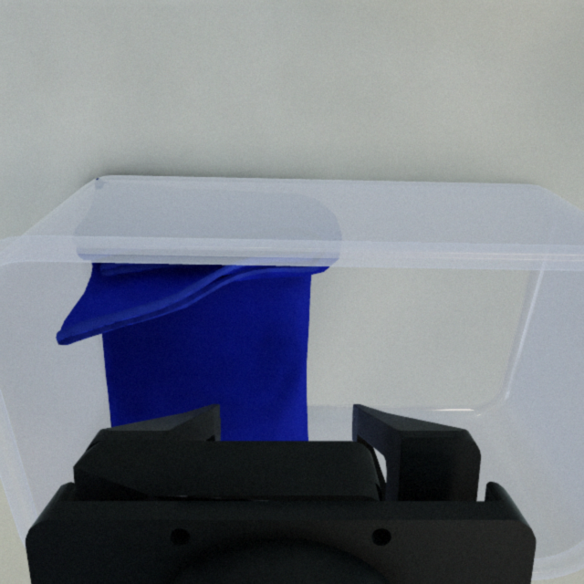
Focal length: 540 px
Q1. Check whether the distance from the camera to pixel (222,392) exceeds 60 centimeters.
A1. nope

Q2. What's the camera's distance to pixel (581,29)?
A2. Roughly 21.4 centimeters from the viewpoint.

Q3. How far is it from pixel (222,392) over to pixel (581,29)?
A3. Around 21.6 centimeters.

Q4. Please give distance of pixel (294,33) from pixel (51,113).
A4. Around 10.6 centimeters.

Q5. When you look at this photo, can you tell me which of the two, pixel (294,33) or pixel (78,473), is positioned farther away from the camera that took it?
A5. Pixel (294,33), it's more distant.

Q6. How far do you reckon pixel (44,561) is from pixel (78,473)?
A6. roughly 2.0 centimeters

